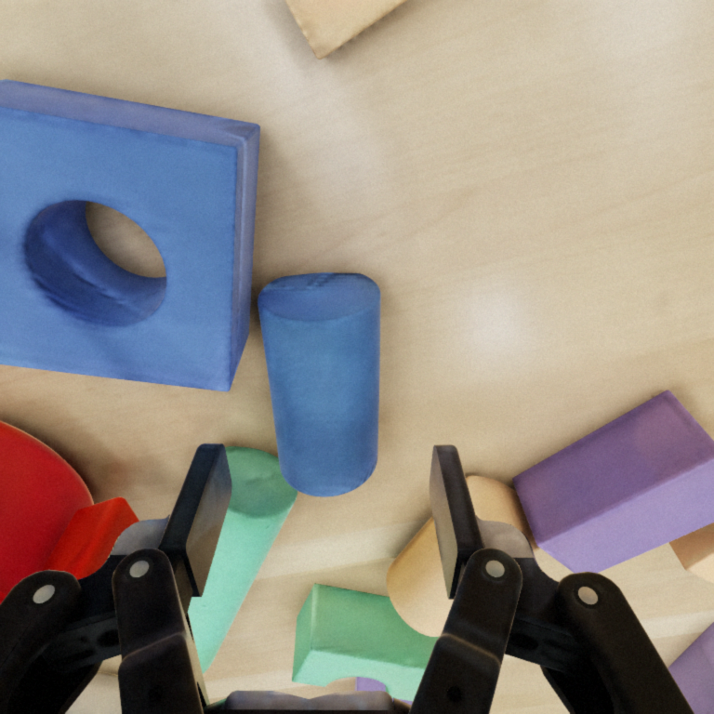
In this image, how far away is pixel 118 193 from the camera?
124 millimetres

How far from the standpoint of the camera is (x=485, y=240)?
169mm

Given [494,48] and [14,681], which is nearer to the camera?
[14,681]

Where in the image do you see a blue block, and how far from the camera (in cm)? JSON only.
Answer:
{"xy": [321, 371], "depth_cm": 15.4}

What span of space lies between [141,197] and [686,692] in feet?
1.40

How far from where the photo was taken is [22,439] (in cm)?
20.5

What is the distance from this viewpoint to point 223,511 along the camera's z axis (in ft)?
0.48

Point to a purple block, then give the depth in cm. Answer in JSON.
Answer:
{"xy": [606, 516], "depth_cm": 19.1}

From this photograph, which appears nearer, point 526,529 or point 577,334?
point 577,334

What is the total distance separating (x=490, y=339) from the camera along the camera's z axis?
0.19 meters

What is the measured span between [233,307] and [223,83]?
0.07 metres

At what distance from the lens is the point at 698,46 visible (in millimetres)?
138

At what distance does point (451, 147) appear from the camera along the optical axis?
6.00 inches

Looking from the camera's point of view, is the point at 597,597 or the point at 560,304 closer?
the point at 597,597

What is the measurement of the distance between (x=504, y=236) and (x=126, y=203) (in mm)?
118

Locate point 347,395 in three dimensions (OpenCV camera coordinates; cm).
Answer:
(-0.3, 1.3, 16.2)

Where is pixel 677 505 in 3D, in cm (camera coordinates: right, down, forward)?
(12.3, 5.7, 18.7)

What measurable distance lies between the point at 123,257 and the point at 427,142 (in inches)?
4.35

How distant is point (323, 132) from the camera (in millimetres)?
150
